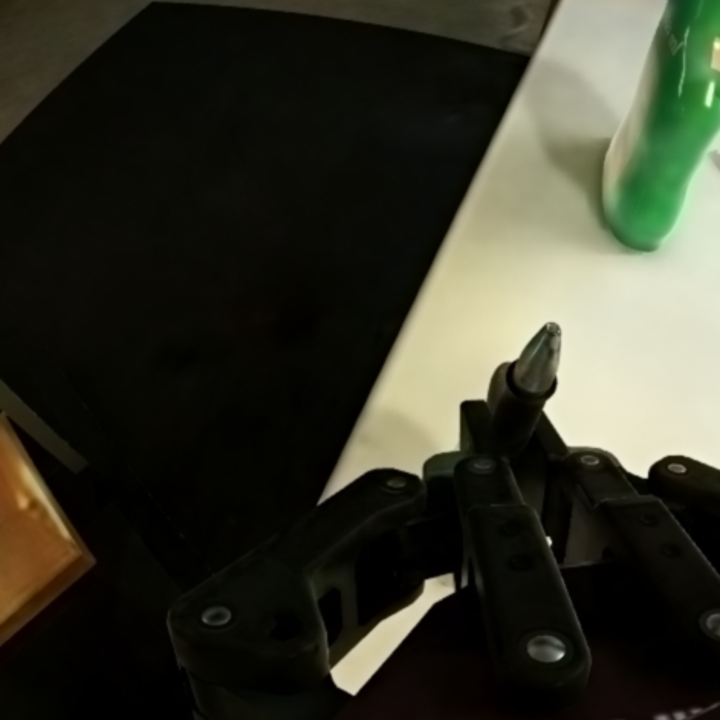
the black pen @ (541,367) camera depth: 12 cm
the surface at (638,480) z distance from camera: 12 cm
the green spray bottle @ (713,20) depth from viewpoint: 26 cm
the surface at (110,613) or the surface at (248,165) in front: the surface at (110,613)
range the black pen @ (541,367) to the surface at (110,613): 129 cm
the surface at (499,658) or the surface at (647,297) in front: the surface at (499,658)
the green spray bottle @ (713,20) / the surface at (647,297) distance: 17 cm
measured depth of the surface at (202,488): 130 cm
